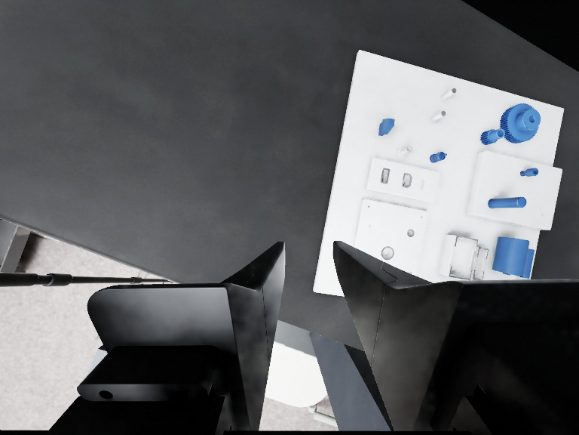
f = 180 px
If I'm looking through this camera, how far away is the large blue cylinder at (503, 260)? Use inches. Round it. I'd say 12 in.
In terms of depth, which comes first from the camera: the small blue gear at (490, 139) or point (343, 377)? The small blue gear at (490, 139), I think.
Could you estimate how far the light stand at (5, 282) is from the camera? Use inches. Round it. Estimated at 15 in.
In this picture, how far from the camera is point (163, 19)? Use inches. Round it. The camera is 10 in from point (163, 19).
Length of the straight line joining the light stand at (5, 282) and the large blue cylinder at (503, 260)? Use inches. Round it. ~37 in
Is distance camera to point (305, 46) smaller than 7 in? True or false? False.
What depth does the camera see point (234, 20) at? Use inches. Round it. 11 in, roughly.
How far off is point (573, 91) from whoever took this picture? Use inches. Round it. Maybe 13 in.
